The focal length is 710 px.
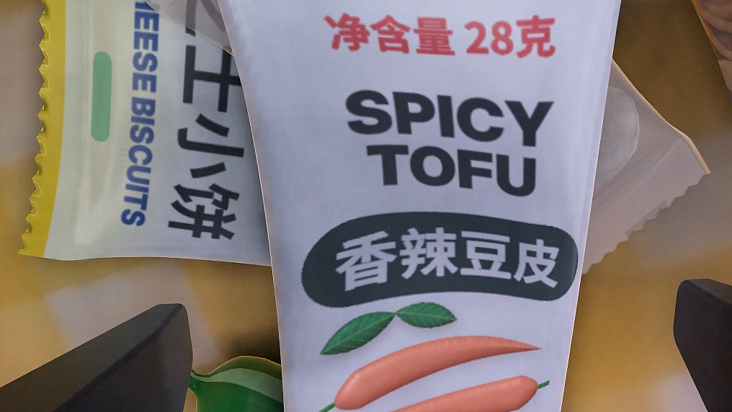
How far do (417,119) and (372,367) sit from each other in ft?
0.146

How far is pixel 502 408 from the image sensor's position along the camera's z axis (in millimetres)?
130

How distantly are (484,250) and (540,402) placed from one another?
3.6 centimetres

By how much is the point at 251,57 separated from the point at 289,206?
0.023 meters

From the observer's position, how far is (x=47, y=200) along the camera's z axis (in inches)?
4.73

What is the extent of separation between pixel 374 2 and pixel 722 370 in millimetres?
68

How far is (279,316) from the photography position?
11.6cm

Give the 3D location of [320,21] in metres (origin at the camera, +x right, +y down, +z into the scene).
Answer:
(-0.006, -0.025, 0.095)

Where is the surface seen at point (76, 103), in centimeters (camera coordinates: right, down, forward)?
(-4.8, -1.7, 11.7)

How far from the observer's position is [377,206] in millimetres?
109

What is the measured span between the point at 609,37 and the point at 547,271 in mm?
39

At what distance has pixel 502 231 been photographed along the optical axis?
11.4 centimetres

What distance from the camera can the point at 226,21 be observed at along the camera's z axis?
3.71 inches

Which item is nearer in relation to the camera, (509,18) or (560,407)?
(509,18)

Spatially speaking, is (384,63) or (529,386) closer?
(384,63)

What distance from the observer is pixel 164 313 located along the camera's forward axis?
0.102m

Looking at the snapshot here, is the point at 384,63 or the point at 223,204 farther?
the point at 223,204

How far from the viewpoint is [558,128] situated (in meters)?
0.106

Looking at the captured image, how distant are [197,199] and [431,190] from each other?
41mm

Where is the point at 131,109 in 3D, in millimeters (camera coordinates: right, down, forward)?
(-38, -16, 116)

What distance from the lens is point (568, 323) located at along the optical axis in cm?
12.5
